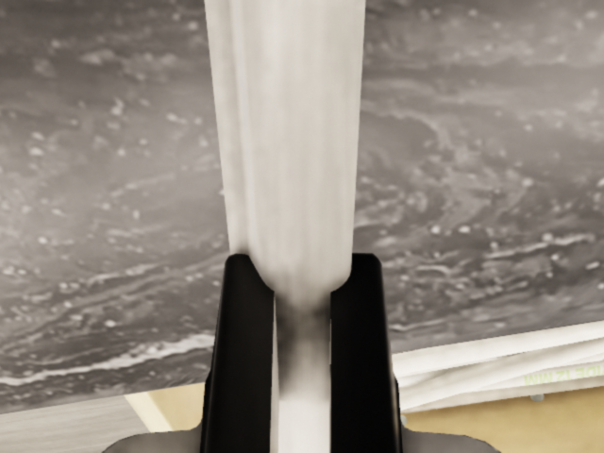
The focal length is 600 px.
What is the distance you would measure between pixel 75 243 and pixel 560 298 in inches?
4.78

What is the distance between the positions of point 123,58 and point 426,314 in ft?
0.316

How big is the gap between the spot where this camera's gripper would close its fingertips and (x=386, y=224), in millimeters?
53

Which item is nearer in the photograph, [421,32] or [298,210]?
[298,210]

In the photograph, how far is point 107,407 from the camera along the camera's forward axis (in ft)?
5.416

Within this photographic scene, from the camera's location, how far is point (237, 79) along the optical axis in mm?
65

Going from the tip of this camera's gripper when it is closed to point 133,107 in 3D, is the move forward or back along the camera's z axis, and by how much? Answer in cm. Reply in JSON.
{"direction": "forward", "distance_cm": 3.0}

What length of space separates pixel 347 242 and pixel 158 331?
10.2 cm

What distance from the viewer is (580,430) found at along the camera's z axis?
1.185 feet

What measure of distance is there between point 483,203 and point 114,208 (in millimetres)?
83

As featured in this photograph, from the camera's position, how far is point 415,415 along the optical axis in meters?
0.397

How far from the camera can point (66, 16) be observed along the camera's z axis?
108mm

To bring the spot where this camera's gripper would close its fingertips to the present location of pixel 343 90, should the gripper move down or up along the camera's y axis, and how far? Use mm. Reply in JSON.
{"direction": "up", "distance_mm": 25}

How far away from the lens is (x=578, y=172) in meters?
0.128

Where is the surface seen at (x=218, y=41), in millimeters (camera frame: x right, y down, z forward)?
(-9, -20, 64)

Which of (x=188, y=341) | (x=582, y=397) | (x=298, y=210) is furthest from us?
(x=582, y=397)

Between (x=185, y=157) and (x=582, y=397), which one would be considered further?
(x=582, y=397)

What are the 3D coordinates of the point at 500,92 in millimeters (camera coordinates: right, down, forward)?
(39, -26, 116)

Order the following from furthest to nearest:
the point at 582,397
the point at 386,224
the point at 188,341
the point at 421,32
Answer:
the point at 582,397 > the point at 188,341 > the point at 386,224 > the point at 421,32

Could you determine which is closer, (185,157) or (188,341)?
(185,157)

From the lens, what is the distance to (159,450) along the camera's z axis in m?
0.060

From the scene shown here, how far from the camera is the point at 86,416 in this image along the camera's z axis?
1.679m

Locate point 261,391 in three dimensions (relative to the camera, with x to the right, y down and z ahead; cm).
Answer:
(-0.4, 1.7, 6.3)

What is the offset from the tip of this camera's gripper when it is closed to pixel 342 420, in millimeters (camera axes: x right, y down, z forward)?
(3, 8, -30)

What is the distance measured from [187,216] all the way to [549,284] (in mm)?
91

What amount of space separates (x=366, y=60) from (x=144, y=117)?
46mm

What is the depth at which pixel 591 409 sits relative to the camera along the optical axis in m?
0.370
